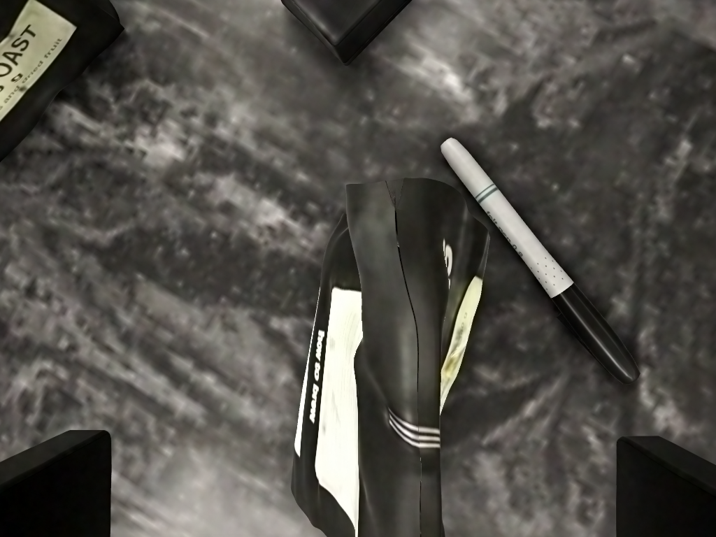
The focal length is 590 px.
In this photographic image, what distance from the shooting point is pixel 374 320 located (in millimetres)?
144

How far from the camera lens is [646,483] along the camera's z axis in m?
0.090

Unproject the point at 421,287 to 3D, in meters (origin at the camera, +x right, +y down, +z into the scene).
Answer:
(0.015, 0.004, 0.136)

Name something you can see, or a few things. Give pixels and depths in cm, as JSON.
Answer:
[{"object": "marker", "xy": [504, 211], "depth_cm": 26.3}, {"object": "smaller black packet", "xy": [379, 331], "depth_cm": 14.4}]

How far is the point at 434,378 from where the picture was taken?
0.140 m

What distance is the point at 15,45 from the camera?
252 millimetres

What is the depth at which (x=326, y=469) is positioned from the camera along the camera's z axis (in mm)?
223

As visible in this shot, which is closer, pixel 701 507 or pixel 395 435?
pixel 701 507

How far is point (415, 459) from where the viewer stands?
5.59 inches

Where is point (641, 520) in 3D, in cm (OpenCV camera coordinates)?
(4.4, 3.9, 9.1)

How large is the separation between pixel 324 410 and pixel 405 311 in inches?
4.14

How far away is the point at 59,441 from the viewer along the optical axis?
3.59 inches

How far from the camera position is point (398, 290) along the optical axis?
0.449 feet

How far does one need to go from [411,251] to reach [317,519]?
0.463ft

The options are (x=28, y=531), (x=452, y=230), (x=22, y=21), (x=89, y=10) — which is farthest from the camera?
(x=89, y=10)

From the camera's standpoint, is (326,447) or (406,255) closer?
(406,255)

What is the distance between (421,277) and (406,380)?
0.026m

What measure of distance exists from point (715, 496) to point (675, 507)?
11 mm
